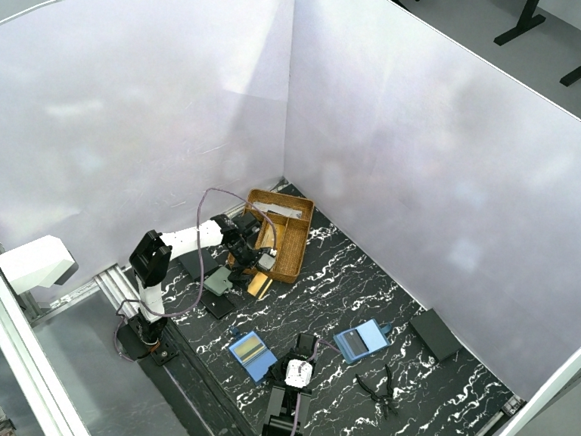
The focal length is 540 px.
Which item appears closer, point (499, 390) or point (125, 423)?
point (125, 423)

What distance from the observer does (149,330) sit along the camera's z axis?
1638 millimetres

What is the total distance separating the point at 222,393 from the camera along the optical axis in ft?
5.47

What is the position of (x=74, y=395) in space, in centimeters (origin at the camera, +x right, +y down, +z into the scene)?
(-64.5, 53.0, 162.8)

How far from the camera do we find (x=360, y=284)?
1.92 metres

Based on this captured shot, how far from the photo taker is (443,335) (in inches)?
70.47

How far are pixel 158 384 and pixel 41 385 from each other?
3.424 ft

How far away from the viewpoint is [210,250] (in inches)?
77.67

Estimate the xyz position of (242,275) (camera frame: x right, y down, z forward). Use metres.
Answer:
(-0.147, 0.177, 1.669)

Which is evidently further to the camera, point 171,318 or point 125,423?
point 171,318

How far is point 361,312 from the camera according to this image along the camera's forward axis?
1854mm

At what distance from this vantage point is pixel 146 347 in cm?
172.2

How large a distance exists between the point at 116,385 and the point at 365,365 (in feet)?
2.53

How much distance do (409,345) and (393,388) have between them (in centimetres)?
16.3

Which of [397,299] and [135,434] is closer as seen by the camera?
[135,434]

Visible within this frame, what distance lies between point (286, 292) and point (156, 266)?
0.59m

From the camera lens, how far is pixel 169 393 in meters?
1.65
